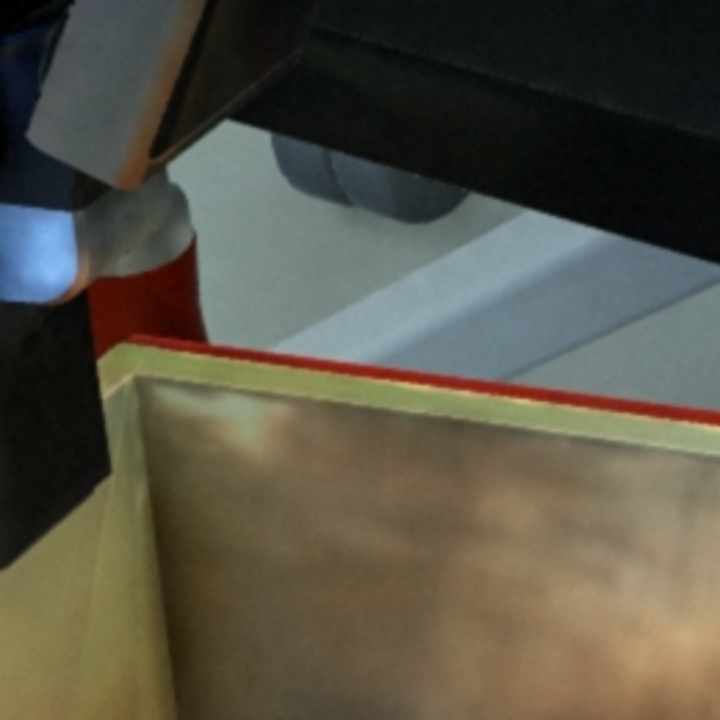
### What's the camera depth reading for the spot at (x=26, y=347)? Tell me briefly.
Roughly 654 millimetres.

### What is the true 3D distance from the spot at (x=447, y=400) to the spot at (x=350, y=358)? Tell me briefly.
~1389 millimetres

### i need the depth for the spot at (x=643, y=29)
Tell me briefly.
860 millimetres from the camera.

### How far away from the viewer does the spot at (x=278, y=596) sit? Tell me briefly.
Looks like 712 millimetres.

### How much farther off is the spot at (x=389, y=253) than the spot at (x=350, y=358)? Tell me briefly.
Around 319 millimetres, I think.

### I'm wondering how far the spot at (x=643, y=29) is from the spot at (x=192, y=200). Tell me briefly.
I get 1601 millimetres.

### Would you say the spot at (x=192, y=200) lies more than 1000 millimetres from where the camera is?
yes

